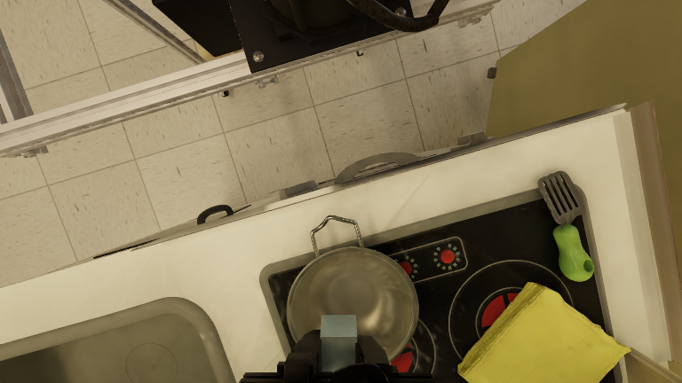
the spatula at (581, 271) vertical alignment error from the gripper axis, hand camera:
4.7 centimeters up
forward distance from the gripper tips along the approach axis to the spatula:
2.0 centimeters
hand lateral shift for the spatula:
18.5 centimeters to the right
